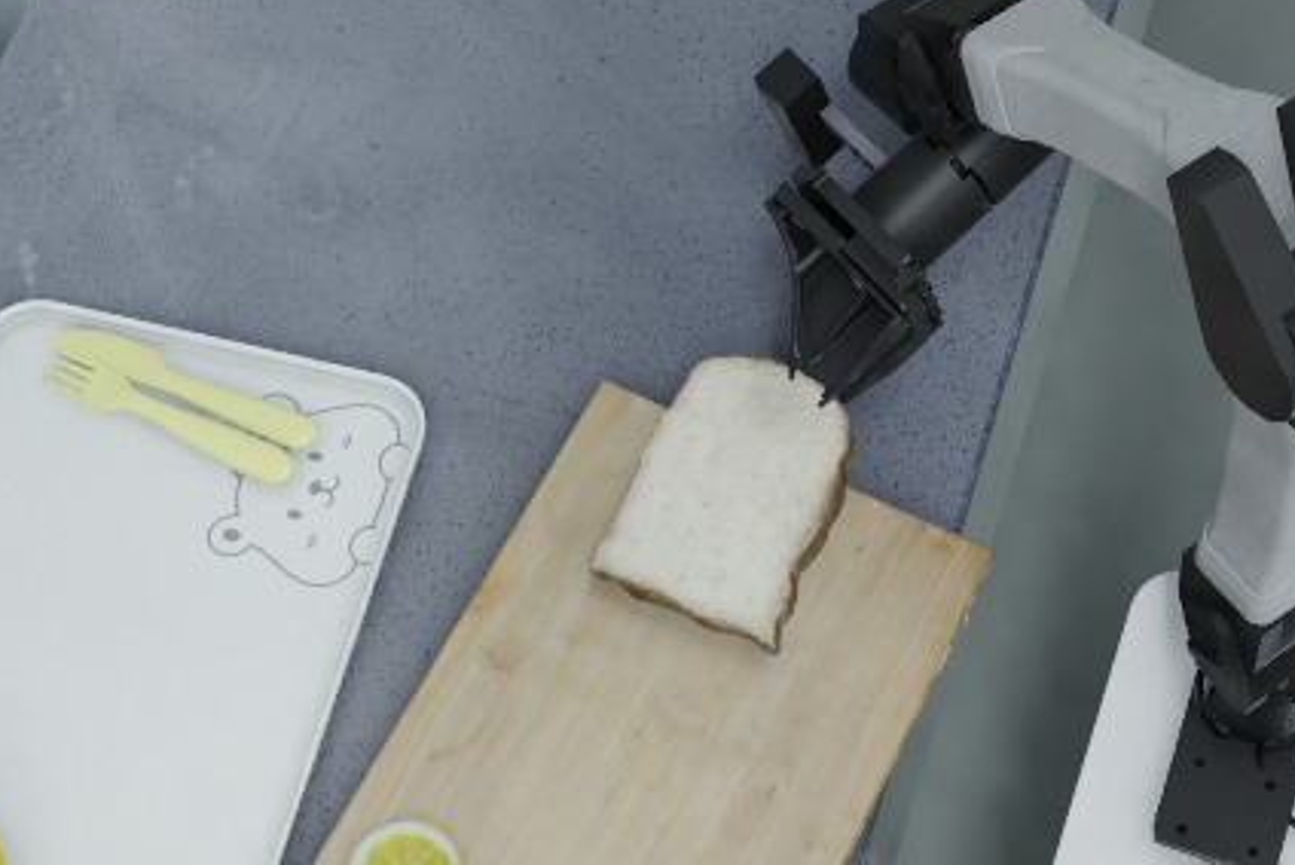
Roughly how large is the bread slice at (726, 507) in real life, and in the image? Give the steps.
True size ≈ 13.8 cm
Edge pixels: (681, 614), (787, 368)
Apparent size = √((787 − 681)² + (614 − 368)²) = 268 px
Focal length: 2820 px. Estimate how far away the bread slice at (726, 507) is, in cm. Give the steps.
Depth = focal length × true size / apparent size = 2820 × 13.8 / 268 = 145.2 cm
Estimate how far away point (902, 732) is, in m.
1.453
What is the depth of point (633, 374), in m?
1.575
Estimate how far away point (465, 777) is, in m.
1.440
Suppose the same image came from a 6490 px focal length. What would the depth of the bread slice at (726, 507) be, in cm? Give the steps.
Depth = focal length × true size / apparent size = 6490 × 13.8 / 268 = 334.2 cm
